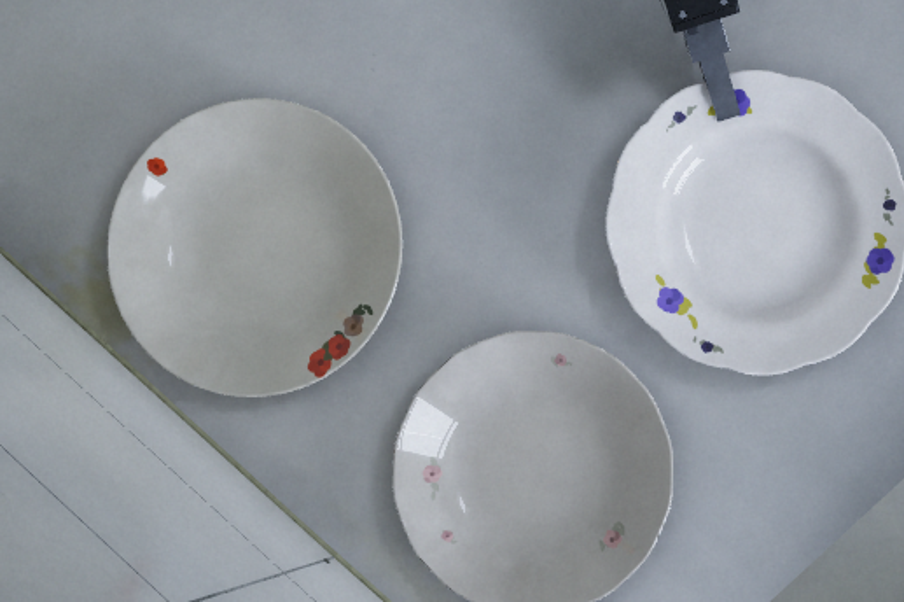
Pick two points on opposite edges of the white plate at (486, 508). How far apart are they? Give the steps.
Actual span ≈ 18.6 cm
Edges: (393, 466), (673, 466)
Span in the image = 673 - 393 = 280 px
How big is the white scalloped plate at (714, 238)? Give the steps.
Actual span ≈ 19.9 cm
Edges: (647, 120), (868, 323)
Span in the image = √((868 - 647)² + (323 - 120)²) = 300 px
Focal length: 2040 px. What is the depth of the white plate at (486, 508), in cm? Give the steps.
Distance from the camera = focal length × actual span / span in the image = 2040 × 18.6 / 280 = 135.5 cm
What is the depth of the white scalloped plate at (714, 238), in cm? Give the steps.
Distance from the camera = focal length × actual span / span in the image = 2040 × 19.9 / 300 = 135.3 cm
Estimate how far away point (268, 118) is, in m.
1.400
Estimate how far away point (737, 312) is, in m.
1.365
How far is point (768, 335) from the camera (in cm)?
135.3
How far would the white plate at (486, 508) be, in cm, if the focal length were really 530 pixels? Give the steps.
Distance from the camera = focal length × actual span / span in the image = 530 × 18.6 / 280 = 35.2 cm
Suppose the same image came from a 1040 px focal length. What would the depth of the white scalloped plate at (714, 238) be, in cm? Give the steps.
Distance from the camera = focal length × actual span / span in the image = 1040 × 19.9 / 300 = 69.0 cm
